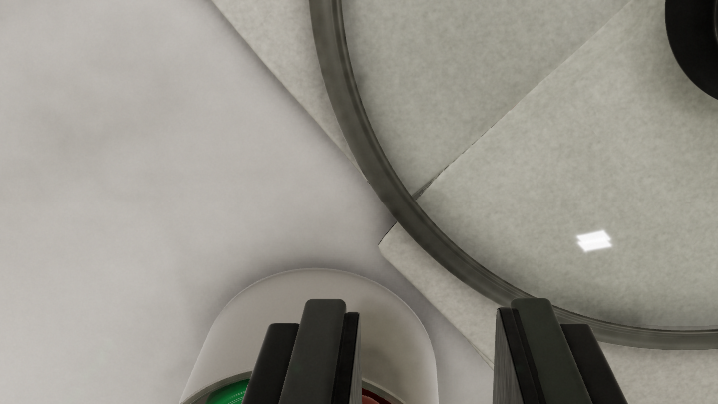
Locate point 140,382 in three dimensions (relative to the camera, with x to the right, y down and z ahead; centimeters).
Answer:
(-8.2, 6.8, 30.8)

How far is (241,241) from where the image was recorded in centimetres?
28.3

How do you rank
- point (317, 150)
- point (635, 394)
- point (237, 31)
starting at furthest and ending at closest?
1. point (635, 394)
2. point (317, 150)
3. point (237, 31)

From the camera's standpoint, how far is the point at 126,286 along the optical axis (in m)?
0.292

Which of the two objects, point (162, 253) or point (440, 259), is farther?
point (162, 253)

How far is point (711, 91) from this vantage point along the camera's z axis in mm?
212

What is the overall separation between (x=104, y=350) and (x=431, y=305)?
12.2cm

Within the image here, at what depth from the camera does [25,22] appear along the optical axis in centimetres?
25.8

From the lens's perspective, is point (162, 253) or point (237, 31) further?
point (162, 253)

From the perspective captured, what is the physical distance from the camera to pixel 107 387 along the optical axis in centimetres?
31.0

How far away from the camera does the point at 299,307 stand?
257 mm

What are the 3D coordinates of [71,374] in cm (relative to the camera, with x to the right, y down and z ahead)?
(-10.7, 6.5, 30.8)

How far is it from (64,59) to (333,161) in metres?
0.090

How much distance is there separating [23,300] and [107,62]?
0.096m

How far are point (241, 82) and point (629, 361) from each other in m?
0.166

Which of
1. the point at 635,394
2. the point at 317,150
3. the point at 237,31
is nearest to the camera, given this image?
the point at 237,31

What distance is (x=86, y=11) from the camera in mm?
256

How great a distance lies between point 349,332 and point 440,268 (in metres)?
0.163

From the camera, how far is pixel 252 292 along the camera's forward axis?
0.278m

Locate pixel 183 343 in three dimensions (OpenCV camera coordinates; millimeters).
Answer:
(-64, 52, 301)

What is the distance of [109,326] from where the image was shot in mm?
299

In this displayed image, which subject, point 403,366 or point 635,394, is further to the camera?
point 635,394

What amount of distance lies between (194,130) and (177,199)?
0.084 feet
